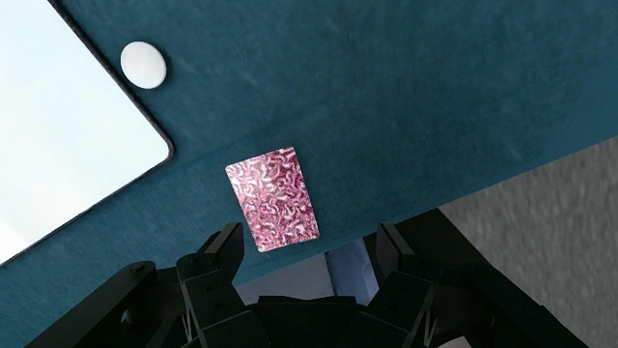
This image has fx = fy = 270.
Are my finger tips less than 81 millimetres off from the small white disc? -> no
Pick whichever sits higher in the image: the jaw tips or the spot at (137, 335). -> the jaw tips
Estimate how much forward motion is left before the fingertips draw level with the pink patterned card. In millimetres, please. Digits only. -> 81
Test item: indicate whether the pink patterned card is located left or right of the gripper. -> left
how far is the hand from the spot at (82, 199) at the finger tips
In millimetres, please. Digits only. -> 204
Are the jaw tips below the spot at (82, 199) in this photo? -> yes
